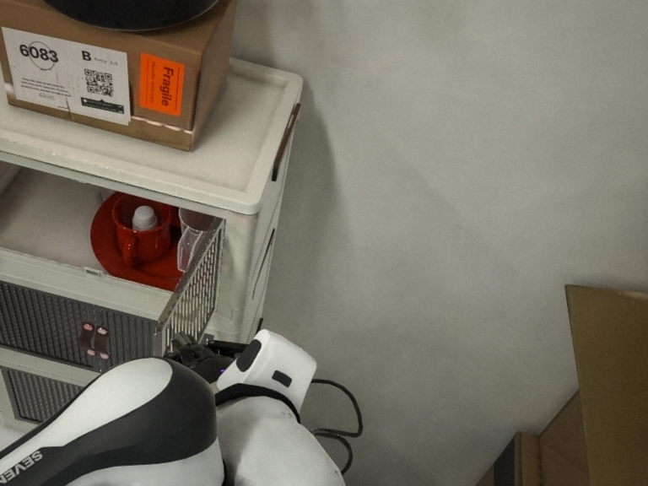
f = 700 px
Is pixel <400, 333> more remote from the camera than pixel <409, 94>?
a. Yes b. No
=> a
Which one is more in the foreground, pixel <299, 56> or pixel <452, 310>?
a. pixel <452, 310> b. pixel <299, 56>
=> b
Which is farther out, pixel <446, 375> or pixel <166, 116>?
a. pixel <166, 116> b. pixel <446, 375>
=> b
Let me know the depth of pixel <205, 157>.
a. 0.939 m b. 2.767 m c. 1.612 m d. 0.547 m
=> a
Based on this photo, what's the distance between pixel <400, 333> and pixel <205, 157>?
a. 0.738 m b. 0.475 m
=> a
